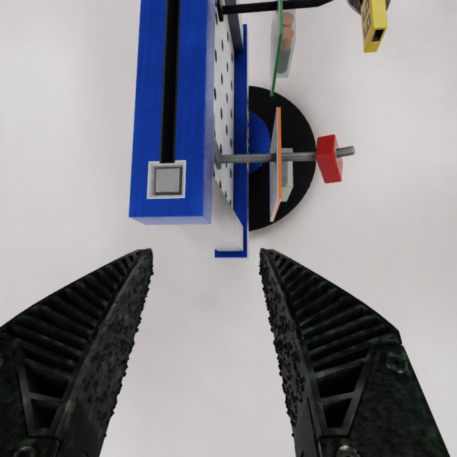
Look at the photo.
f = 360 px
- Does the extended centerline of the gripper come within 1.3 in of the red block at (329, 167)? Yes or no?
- No.
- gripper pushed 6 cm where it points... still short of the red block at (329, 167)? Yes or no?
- Yes.
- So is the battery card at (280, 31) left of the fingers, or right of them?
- Right.
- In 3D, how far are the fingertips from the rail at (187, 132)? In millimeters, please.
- Roughly 44 mm.
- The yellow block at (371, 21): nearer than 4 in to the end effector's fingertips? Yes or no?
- No.
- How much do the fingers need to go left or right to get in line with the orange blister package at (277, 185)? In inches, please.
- Right 1.4 in.
